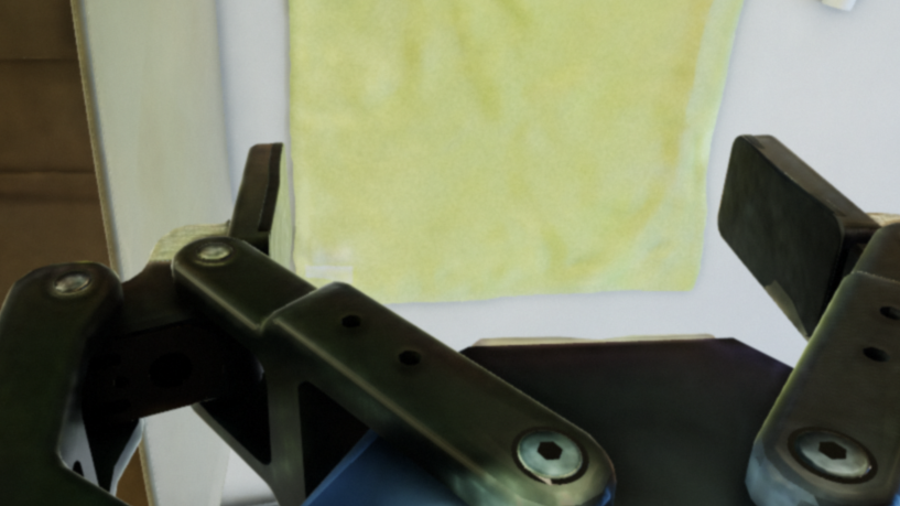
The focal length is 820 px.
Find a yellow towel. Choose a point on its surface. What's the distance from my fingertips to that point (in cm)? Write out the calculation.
Where the fingertips would meet: pixel (496, 154), depth ≈ 17.0 cm
Yellow towel: pixel (518, 112), depth ≈ 57.5 cm
Forward = object depth - fingertip depth = 57.5 - 17.0 = 40.5 cm
Right of the fingertips ≈ 8.4 cm
Down from the fingertips ≈ -4.0 cm
Straight-line distance = √(forward² + right² + down²) = √(40.5² + 8.4² + (-4.0)²) = 41.6 cm
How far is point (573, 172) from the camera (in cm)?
59.6
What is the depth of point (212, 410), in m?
0.117
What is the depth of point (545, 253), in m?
0.627
